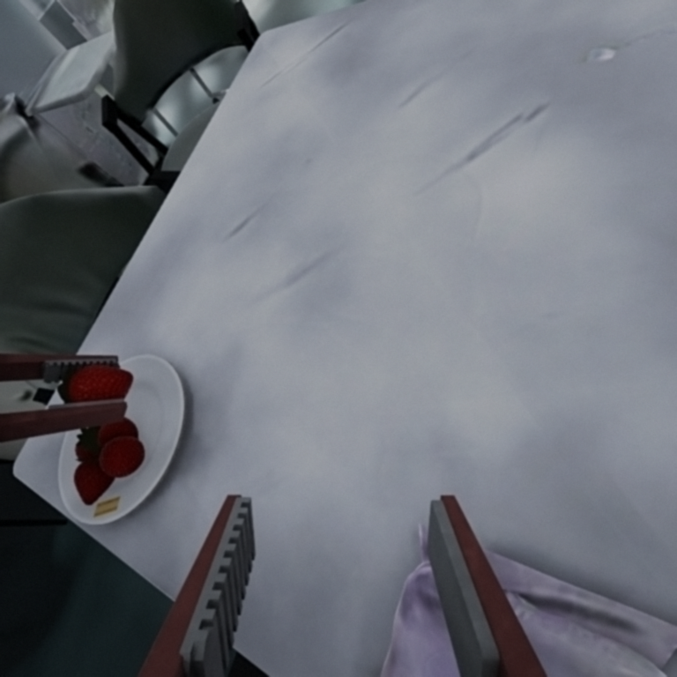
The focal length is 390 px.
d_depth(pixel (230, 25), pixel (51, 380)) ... 883 millimeters.
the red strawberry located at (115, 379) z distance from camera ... 256 millimeters.
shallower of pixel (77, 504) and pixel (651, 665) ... Pixel (651, 665).
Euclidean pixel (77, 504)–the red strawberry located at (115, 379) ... 177 millimeters.
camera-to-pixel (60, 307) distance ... 849 millimeters.
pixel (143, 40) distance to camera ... 1200 millimeters.
